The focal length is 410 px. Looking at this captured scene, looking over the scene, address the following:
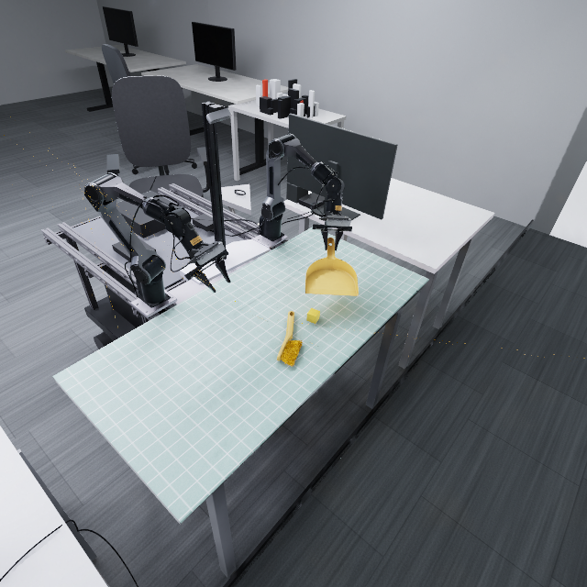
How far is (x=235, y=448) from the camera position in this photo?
1038 millimetres

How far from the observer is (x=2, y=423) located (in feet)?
6.222

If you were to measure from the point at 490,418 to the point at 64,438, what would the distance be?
201.7cm

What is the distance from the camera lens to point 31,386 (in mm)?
2062

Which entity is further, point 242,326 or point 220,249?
point 242,326

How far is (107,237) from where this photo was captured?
5.978 ft

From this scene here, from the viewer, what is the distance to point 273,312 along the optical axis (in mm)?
1445

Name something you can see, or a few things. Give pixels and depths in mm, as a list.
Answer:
- yellow dustpan [340,282]: 1438 mm
- yellow brush [288,358]: 1261 mm

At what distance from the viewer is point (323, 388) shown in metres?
2.122

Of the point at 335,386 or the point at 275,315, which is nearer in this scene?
the point at 275,315

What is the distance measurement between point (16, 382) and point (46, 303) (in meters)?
0.635

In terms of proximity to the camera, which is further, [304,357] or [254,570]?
[254,570]

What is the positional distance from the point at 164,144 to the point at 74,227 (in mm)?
1199

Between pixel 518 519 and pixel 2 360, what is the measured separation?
8.485 ft

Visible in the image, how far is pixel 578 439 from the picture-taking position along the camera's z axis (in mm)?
1944

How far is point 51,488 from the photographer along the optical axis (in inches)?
65.97

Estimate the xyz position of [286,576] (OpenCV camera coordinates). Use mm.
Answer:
(-25, 1018, 1467)

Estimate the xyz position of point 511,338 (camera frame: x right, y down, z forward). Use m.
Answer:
(1.315, 0.274, 2.462)
